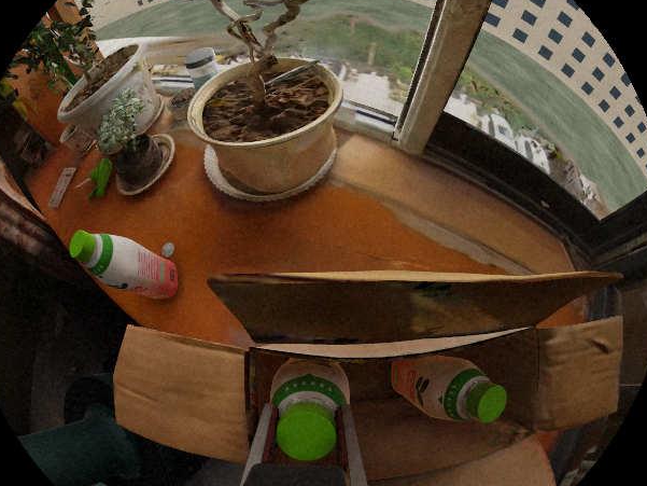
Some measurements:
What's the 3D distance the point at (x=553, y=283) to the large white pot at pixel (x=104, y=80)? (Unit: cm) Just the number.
73.6
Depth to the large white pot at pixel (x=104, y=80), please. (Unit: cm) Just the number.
30.3
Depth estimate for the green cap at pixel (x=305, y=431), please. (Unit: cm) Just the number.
9.4
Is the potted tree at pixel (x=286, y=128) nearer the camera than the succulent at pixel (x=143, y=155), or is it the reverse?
potted tree
